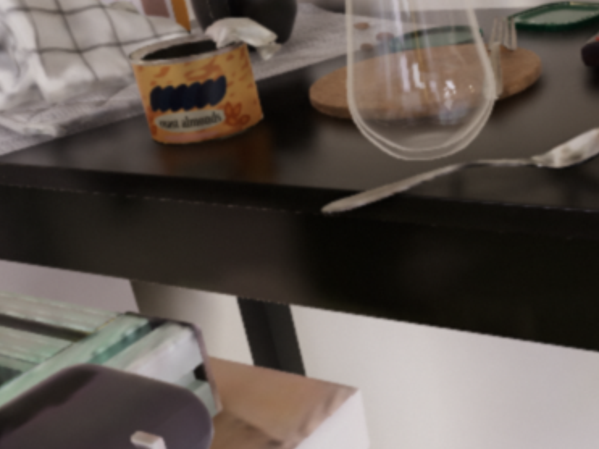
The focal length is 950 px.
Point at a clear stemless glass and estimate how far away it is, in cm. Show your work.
Position in the image: (393, 20)
Opposite edges: (347, 74), (485, 51)
Size in the image = √((485 − 347)² + (74 − 51)²) = 140 px
Physical size ≈ 8.3 cm
Distance = focal length × physical size / size in the image = 950 × 8.3 / 140 = 56.3 cm
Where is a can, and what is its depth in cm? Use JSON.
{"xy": [223, 92], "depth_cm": 67.7}
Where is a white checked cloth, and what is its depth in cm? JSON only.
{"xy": [92, 50], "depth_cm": 83.2}
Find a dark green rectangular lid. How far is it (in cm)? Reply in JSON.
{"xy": [572, 16], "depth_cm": 89.6}
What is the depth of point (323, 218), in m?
0.593
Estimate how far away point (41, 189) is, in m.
0.721
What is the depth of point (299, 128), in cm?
68.8
